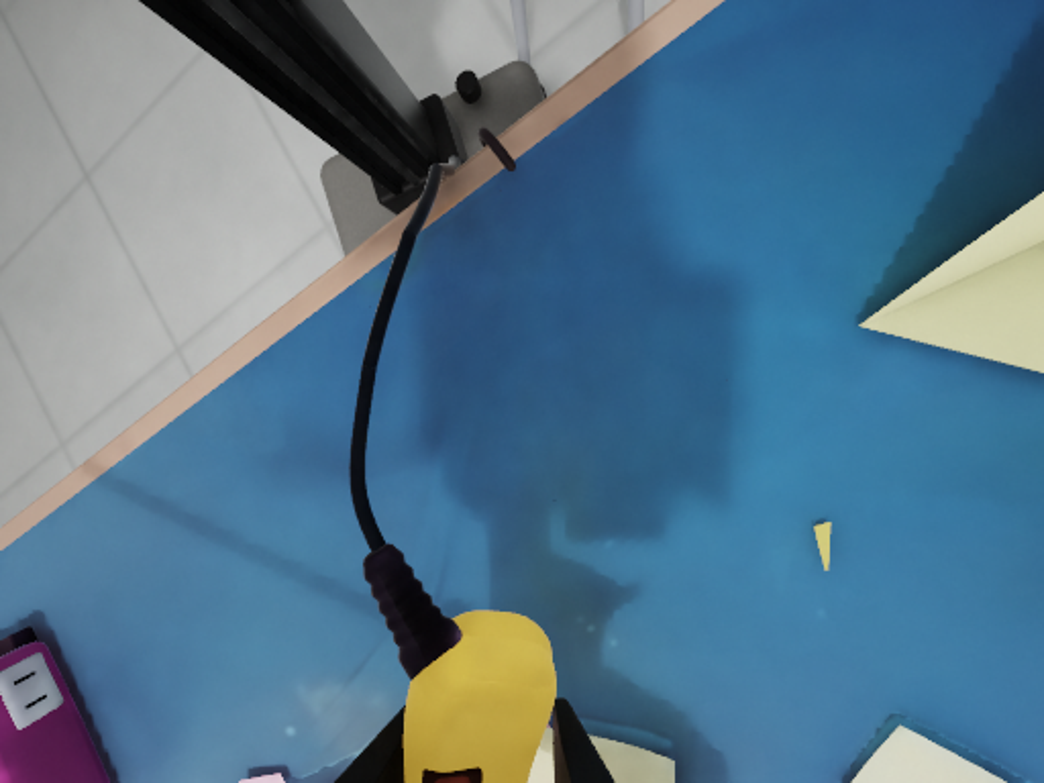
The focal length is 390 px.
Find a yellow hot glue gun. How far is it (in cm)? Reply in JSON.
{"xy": [478, 706], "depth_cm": 6.7}
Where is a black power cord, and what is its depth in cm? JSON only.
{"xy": [388, 306], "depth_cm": 9.3}
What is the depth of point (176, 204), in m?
1.10
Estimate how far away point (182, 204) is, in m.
1.10
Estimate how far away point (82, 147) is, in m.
1.17
